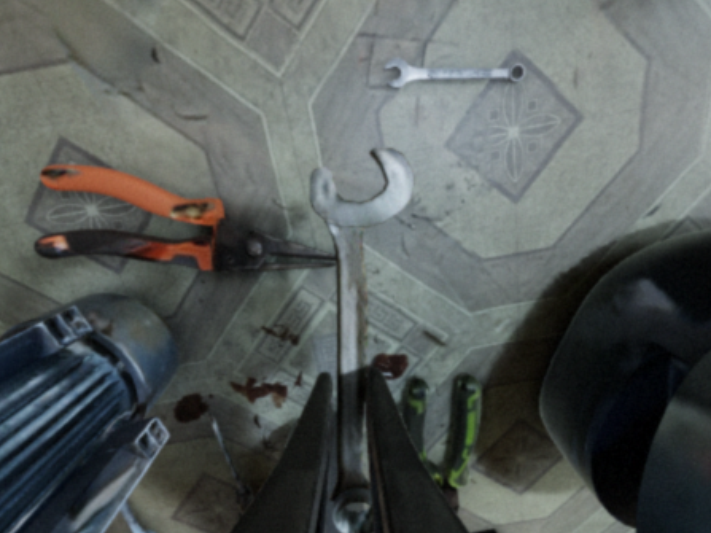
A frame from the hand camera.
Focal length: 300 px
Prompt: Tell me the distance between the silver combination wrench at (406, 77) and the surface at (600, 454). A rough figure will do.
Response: around 13 inches

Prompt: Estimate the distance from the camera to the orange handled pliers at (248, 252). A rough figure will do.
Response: around 10 inches

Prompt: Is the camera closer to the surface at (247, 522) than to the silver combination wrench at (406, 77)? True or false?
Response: true

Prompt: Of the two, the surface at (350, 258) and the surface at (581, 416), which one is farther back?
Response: the surface at (581, 416)

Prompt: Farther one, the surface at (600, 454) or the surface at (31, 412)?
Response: the surface at (600, 454)

